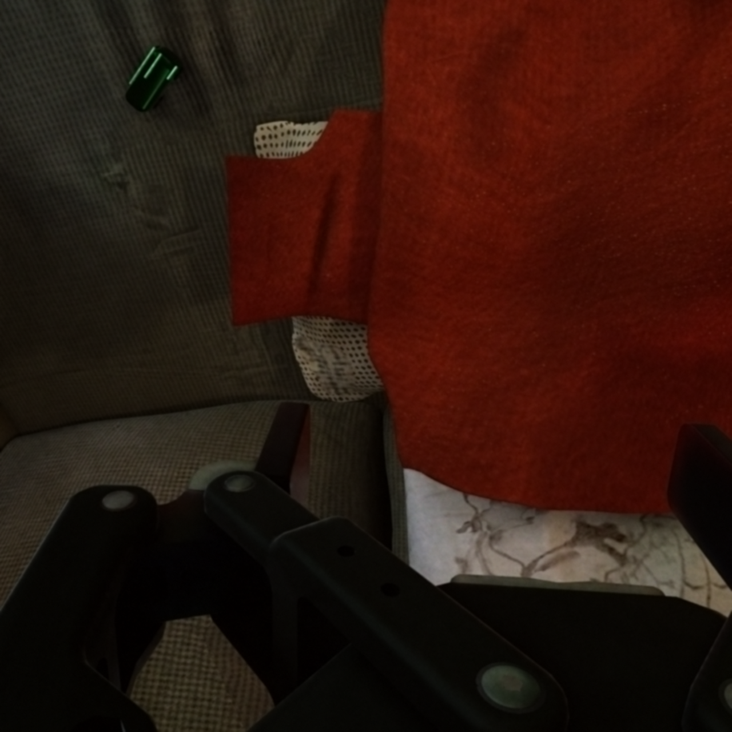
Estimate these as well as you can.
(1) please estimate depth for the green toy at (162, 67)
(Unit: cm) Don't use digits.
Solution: Fifty-seven centimetres.
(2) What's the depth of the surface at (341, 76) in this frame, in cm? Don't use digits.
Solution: Fifty-nine centimetres.
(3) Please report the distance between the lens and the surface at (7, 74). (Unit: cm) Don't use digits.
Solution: Sixty-two centimetres.
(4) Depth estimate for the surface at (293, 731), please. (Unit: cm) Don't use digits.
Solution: Seven centimetres.
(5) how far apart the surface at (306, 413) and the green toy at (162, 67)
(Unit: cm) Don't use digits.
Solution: Fifty-two centimetres.
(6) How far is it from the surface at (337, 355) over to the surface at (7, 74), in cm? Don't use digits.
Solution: Forty centimetres.
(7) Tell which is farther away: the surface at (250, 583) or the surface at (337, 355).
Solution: The surface at (337, 355).
